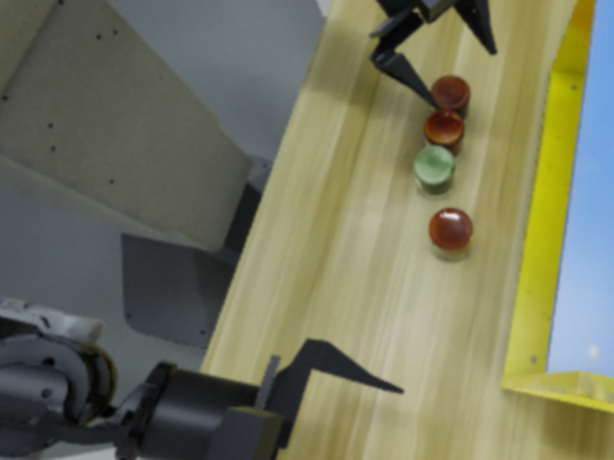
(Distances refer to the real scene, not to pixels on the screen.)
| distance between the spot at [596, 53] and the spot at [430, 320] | 42 centimeters |
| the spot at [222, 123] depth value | 183 centimeters |
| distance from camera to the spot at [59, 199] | 67 centimeters |
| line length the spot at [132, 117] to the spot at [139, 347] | 117 centimeters |
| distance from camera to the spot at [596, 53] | 41 centimeters |
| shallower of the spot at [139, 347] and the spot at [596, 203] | The spot at [596, 203] |
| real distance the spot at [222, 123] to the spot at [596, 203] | 159 centimeters |
